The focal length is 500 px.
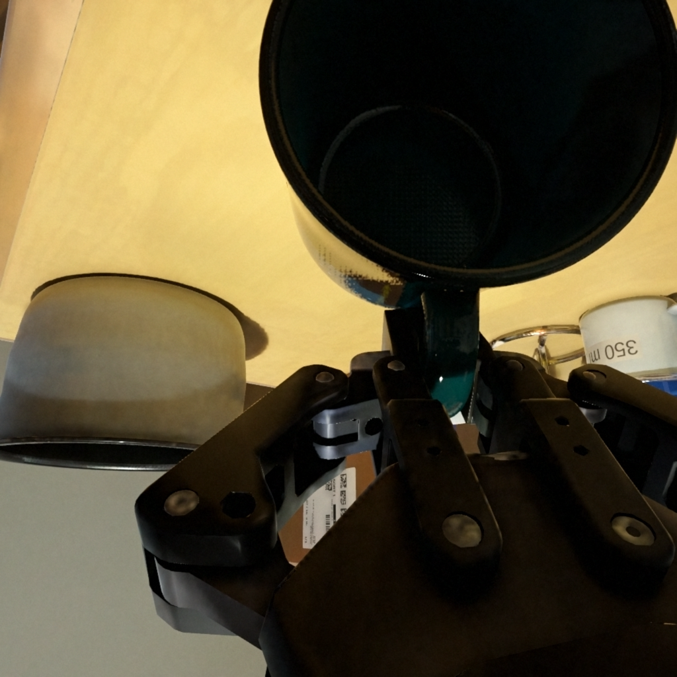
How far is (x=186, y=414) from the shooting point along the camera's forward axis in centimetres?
41.1

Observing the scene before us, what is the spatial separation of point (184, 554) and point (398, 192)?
16.6cm

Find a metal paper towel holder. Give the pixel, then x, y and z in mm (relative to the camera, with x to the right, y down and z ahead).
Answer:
(543, 361), at (243, 27, 589)

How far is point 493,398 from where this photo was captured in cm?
12.8

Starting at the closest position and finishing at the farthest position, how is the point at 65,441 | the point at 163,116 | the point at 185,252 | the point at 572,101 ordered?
the point at 572,101 → the point at 163,116 → the point at 65,441 → the point at 185,252

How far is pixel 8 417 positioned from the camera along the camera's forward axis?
1.284 ft

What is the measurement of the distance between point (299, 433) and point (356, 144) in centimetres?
13.3

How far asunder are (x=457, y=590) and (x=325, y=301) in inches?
16.84

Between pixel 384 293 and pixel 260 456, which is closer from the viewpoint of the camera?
pixel 260 456

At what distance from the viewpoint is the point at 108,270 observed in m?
0.428

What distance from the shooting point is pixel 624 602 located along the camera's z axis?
0.070m

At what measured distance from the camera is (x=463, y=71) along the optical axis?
0.187m

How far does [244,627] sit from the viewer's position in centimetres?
7.9

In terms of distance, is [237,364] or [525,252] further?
[237,364]

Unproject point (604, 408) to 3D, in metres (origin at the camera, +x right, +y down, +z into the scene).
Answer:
(0.065, 0.017, 0.121)

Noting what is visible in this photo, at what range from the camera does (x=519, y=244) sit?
0.565 feet

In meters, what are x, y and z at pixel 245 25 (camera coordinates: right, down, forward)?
(-0.041, -0.138, 0.218)

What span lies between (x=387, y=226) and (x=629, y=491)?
147 mm
